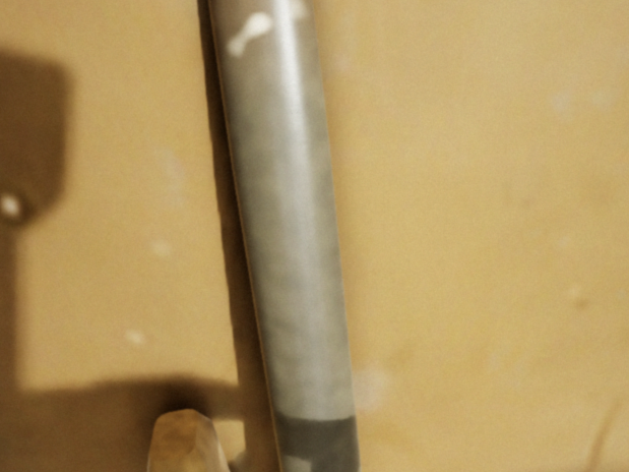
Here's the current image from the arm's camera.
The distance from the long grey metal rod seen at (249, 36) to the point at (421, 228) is 5 centimetres.
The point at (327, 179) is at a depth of 9 centimetres.
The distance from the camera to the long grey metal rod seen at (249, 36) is 8 centimetres.
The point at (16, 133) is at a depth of 9 centimetres.
